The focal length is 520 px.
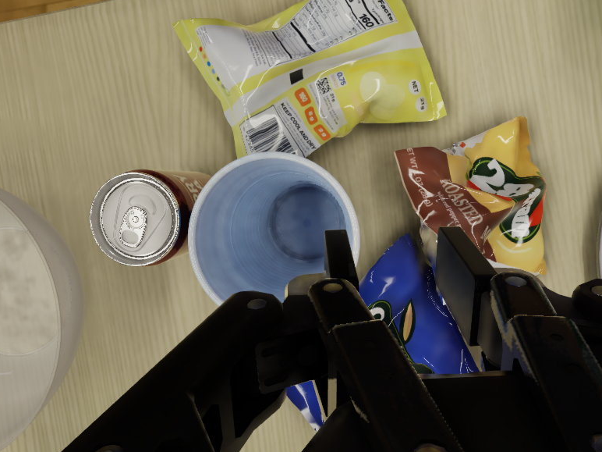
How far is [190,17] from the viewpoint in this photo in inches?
15.20

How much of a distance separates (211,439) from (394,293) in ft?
0.828

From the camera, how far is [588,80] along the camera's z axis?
0.349 m

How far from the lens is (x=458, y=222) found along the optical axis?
30.6 centimetres

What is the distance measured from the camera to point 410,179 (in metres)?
0.316

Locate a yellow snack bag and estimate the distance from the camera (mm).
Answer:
(269,85), 327 mm

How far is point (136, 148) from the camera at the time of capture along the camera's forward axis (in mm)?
401

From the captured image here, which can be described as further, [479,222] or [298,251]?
[298,251]

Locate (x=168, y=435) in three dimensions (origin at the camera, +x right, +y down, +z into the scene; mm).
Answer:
(-21, 32, 81)

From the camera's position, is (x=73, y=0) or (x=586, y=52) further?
(x=73, y=0)

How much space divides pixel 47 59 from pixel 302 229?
0.241 meters

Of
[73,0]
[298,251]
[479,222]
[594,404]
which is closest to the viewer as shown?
[594,404]

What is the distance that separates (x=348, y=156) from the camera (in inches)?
14.88

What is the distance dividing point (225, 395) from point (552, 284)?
12.85 inches

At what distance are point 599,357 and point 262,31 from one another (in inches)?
11.62

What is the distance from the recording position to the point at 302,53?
32.5 cm

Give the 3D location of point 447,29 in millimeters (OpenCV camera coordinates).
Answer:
(105, -140, 360)

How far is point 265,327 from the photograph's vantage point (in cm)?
11.2
